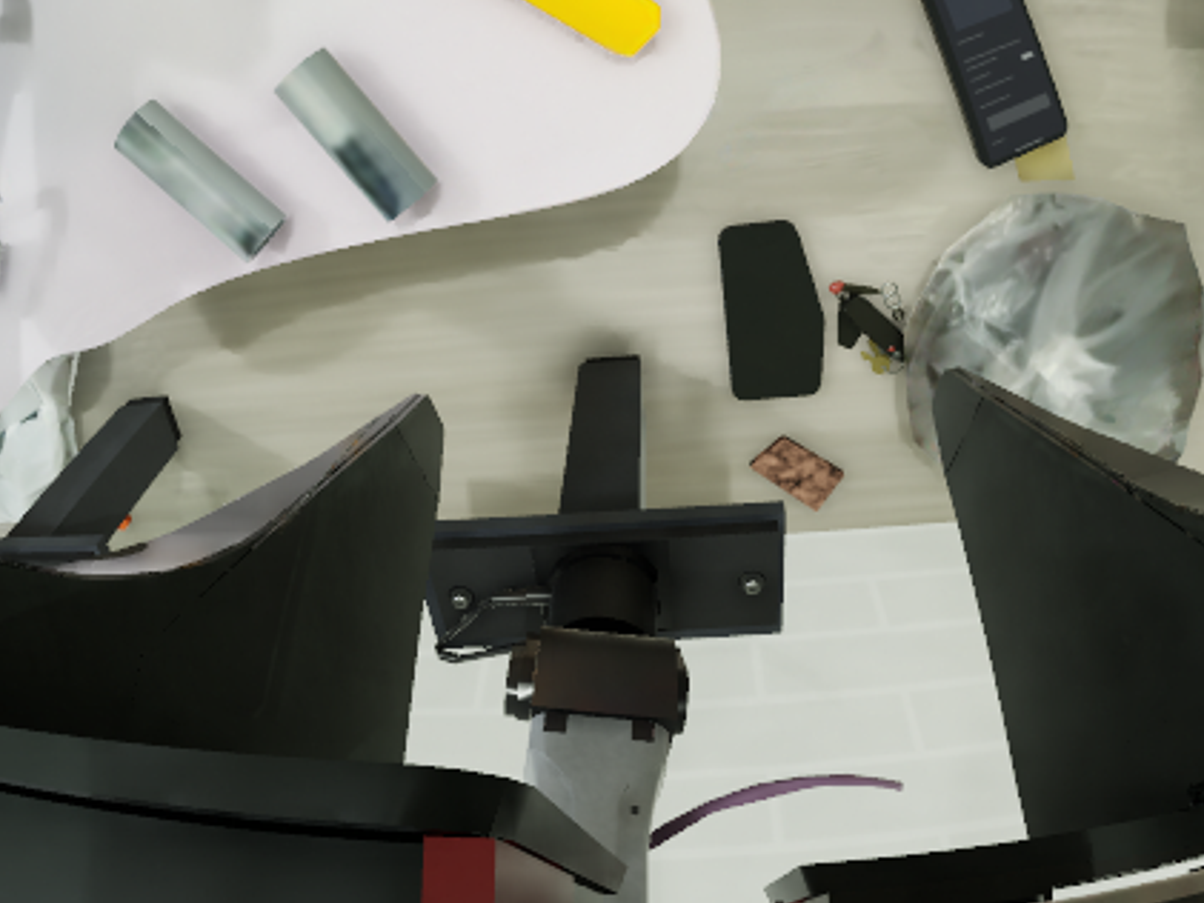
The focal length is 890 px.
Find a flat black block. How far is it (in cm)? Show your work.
Pixel: (759, 327)
Endpoints: (723, 314), (820, 305)
Size in pixels = sqrt((820 - 723)**2 + (314 - 305)**2) = 97 px
Real size ~ 8.1 cm
Depth = focal length * real size / size in pixels = 890 * 8.1 / 97 = 74.3 cm
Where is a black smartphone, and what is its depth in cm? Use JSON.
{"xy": [1016, 78], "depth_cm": 61.5}
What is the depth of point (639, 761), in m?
0.37
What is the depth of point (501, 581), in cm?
52.5
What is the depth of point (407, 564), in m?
0.13
